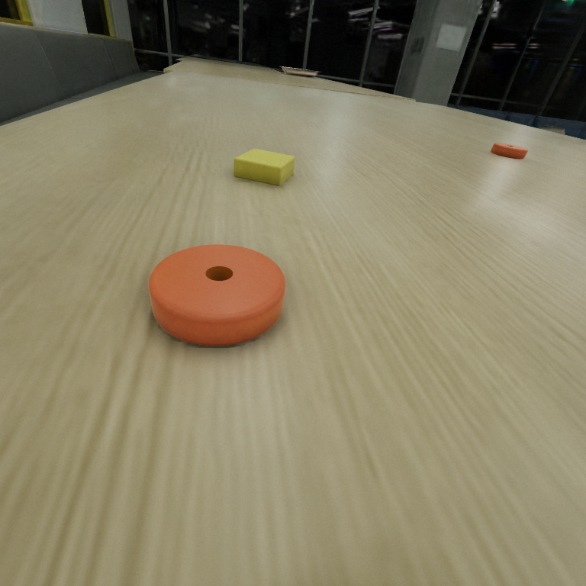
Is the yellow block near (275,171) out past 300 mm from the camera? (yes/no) No.
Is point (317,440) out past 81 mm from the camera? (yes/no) No.
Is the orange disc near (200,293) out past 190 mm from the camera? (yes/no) No.
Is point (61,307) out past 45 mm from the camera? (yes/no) Yes.
